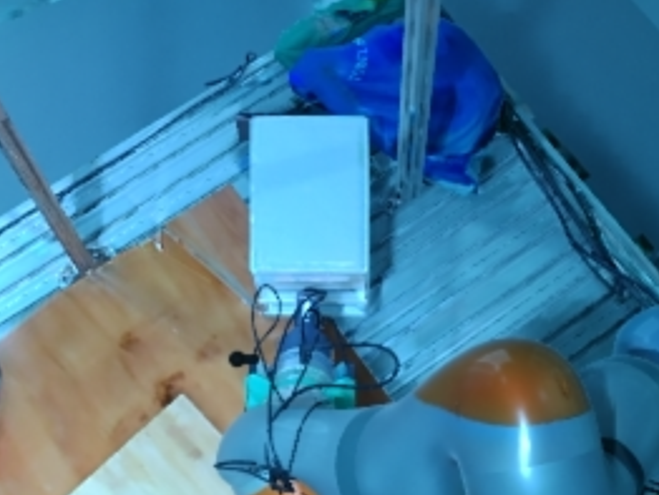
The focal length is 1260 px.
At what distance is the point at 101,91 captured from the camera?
289.0cm

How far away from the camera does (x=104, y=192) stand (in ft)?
6.541

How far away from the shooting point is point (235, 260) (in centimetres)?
194.5

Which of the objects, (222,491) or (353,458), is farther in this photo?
(222,491)

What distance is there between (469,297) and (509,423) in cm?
78.6

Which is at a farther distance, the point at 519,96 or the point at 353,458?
the point at 519,96

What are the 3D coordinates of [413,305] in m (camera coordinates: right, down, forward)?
(0.128, 0.088, 1.918)

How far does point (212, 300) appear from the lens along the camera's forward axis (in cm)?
192.4

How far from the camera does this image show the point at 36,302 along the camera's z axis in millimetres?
1946

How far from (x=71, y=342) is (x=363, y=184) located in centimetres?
50.7

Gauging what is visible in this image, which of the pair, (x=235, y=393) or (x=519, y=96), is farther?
(x=519, y=96)

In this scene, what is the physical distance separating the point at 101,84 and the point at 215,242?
1.067 meters

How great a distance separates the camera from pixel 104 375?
74.30 inches

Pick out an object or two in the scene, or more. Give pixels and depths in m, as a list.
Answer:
- drawer box [285,214]: 1.762 m

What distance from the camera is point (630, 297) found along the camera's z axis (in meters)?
1.914

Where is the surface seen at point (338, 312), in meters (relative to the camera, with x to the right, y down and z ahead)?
(0.014, 0.098, 1.900)

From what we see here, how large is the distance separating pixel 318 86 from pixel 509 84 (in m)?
1.017

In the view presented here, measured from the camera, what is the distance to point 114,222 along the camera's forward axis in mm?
1989
